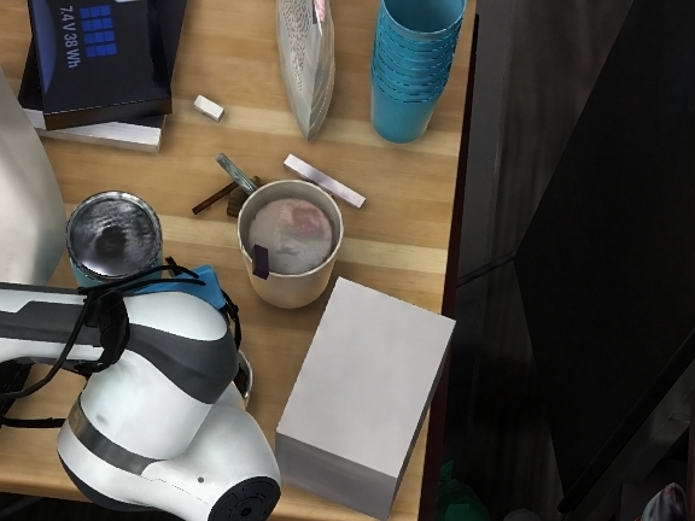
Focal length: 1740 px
Q1. Looking at this photo, what's the depth of the white carton at pixel <380, 372>, in feet? Reply in plain English.
A1. 5.1 feet.

Q2. Depth estimate for the point at <641, 112>, please. Measure in feet. Reply in plain English.
A2. Approximately 6.7 feet.

Q3. Tell which is farther away: the point at <489, 299> or the teal tumbler at pixel <85, 279>. Reply in plain English.
A3. The point at <489, 299>, I'd say.

Q4. Please report how much more distance separates the camera from the point at <494, 12> than from the dark box at pixel <130, 113>. Measure in feet. Reply in plain English.
A4. by 4.2 feet

Q5. Depth to the pouch at pixel <317, 70>, please. Measure in feet. Reply in plain English.
A5. Around 5.4 feet.

Q6. Depth to the point at <250, 47>, please. Measure in feet. Reply in plain English.
A6. 6.0 feet from the camera.

